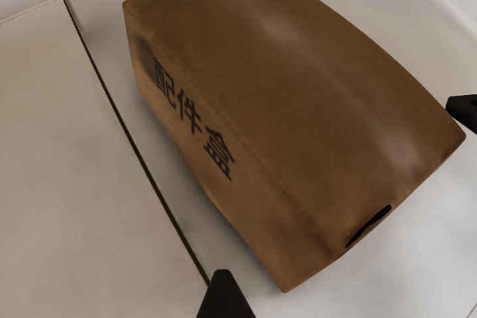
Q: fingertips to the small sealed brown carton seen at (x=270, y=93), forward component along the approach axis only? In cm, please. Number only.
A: 5.3
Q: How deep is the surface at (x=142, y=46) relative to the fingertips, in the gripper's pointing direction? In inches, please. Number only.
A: 3.9
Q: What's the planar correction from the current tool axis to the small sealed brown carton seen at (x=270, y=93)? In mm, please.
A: right: 20 and up: 49
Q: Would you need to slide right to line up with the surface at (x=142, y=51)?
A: Nope
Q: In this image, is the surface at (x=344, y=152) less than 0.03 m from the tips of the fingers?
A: Nope
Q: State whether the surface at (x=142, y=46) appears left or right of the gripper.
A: left
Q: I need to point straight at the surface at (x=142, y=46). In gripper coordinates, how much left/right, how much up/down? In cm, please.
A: left: 4.0 and up: 6.6
